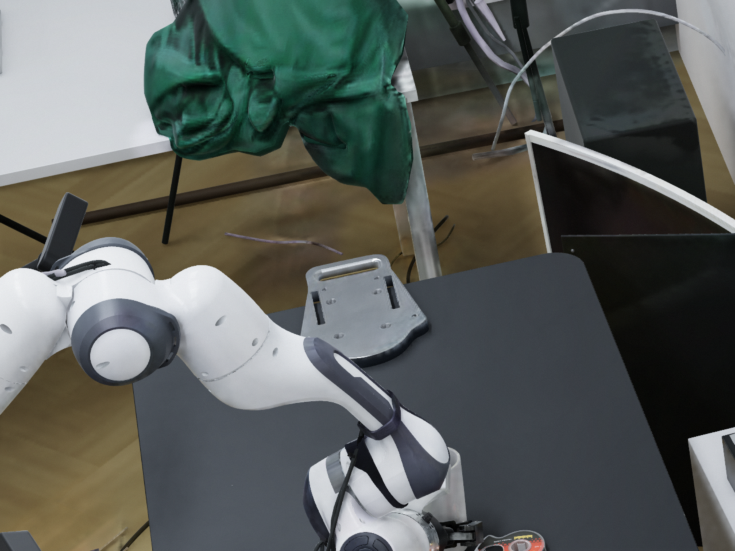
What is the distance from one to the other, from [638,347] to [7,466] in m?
1.384

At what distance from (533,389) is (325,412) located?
0.976 ft

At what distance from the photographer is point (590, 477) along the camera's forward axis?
3.943m

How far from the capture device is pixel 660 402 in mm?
4871

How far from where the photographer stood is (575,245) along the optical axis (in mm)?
4750

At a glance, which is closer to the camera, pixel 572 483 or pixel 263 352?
pixel 263 352

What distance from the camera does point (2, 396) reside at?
3.403 metres

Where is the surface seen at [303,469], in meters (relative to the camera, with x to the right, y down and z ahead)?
(-0.088, 0.268, 4.076)

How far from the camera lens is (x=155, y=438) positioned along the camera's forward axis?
13.795 ft

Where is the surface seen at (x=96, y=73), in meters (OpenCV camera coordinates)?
(-0.487, -0.363, 5.308)

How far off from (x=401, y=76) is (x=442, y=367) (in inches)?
38.87

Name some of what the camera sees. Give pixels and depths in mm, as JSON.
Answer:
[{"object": "metal mounting plate", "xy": [349, 325], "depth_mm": 4340}, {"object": "green cloth", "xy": [207, 88], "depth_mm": 5029}]

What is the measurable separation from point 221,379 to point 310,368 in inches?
4.22

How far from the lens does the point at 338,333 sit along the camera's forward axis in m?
4.327

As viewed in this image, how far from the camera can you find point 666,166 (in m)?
5.354

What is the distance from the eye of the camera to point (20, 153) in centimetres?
509.1

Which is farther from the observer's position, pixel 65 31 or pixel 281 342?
pixel 65 31
